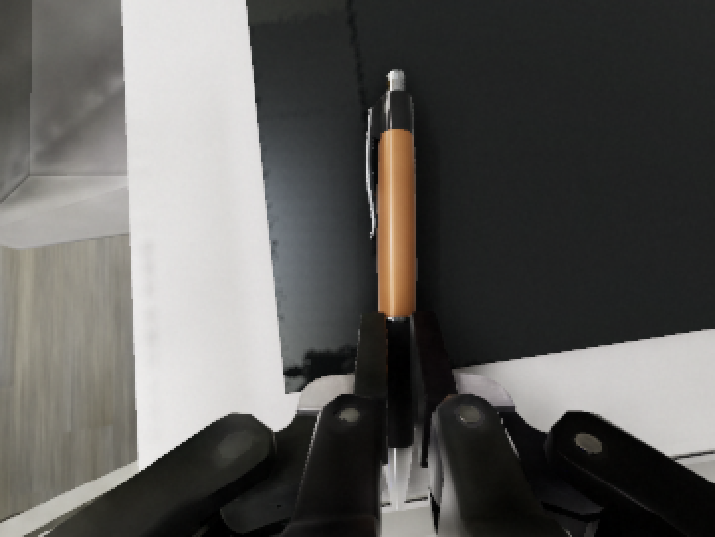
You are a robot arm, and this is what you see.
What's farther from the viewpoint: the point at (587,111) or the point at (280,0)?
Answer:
the point at (280,0)
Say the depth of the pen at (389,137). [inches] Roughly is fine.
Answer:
5 in
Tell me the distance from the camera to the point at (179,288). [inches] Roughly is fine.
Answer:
5 in
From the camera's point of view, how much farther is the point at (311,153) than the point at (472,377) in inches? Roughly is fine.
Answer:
2 in
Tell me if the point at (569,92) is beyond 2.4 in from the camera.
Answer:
yes
